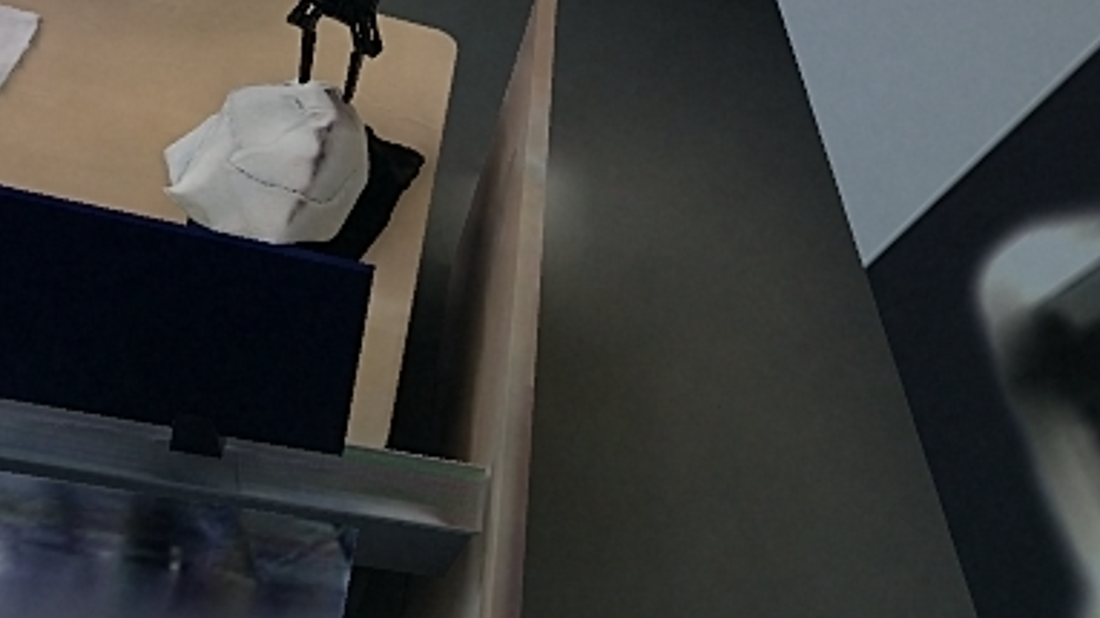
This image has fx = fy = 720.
**Determine whether the crumpled white cloth at pixel (x=294, y=133) is wider than 400 millimeters. Write 1 for yes and 0 for no.**
0

**How much distance separates the camera from the crumpled white cloth at pixel (x=294, y=133)?**
around 972 millimeters

